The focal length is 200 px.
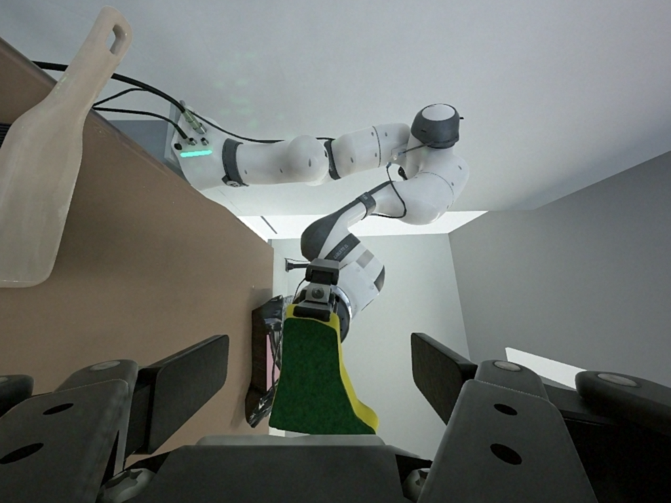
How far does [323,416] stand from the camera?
0.099m

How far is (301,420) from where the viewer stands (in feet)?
0.323

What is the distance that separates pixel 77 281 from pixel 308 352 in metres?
0.297

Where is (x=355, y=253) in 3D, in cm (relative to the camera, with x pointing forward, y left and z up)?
(35.1, -3.6, -0.3)

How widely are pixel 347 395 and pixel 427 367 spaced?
0.050 m

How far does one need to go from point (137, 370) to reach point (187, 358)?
1.6 centimetres

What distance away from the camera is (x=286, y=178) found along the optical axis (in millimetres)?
537

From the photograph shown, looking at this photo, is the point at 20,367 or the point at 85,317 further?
the point at 85,317

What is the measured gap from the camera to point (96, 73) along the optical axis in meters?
0.188

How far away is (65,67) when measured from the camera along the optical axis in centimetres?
37.3

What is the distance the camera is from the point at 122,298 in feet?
0.866

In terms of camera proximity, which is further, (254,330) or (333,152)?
(254,330)

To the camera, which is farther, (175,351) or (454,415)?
(175,351)

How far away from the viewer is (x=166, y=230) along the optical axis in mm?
340

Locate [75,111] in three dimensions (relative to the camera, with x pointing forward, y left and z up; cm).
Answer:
(17.9, 23.8, 12.8)

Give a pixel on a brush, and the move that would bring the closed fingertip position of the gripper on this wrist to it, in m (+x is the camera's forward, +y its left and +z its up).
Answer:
(35,138), offset (0.055, 0.234, 0.141)

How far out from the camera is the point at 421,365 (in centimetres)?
8.0

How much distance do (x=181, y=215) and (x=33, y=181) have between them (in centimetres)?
22.5
